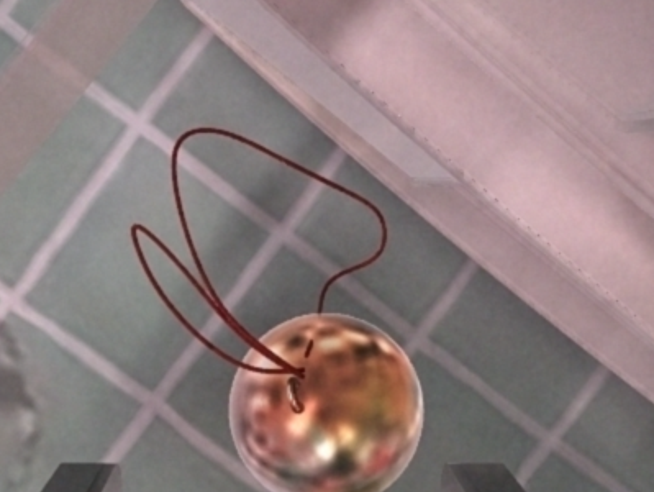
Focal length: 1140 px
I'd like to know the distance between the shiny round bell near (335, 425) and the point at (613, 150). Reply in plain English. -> I get 5.6 centimeters.
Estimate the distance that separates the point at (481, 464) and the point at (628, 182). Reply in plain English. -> Looks like 3.7 centimeters.
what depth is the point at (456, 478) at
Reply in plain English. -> Maybe 12.9 centimeters.
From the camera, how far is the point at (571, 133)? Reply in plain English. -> Roughly 13.1 centimeters.
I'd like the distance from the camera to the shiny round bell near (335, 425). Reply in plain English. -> Roughly 15.9 centimeters from the viewpoint.
